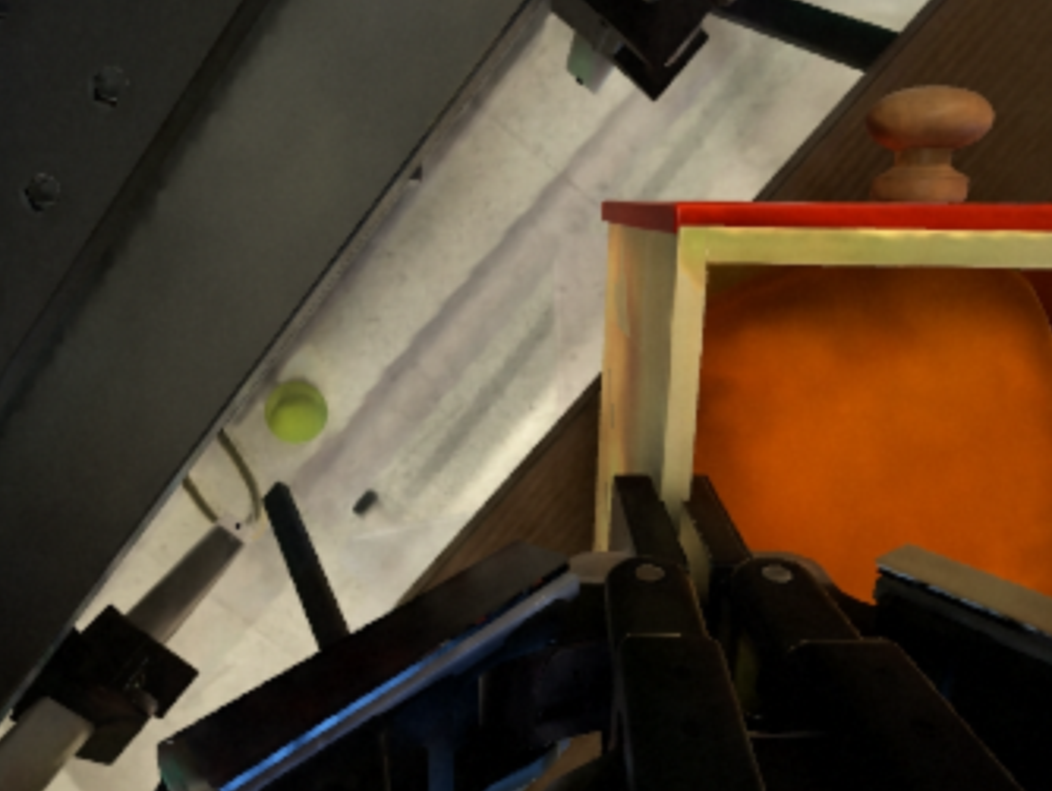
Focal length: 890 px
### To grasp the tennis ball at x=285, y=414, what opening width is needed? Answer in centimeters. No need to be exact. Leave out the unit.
6

